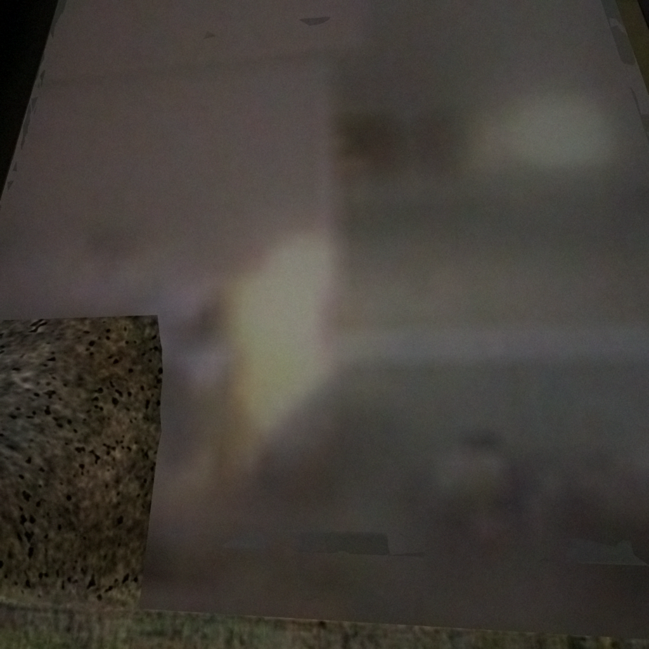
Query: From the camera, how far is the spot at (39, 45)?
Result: 41.1 centimetres
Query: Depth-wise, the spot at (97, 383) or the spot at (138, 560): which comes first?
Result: The spot at (138, 560)
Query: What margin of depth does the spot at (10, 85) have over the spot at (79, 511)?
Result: 14.0 centimetres
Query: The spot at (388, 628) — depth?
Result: 21.7 centimetres
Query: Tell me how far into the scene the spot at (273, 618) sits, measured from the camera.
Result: 22.5 centimetres
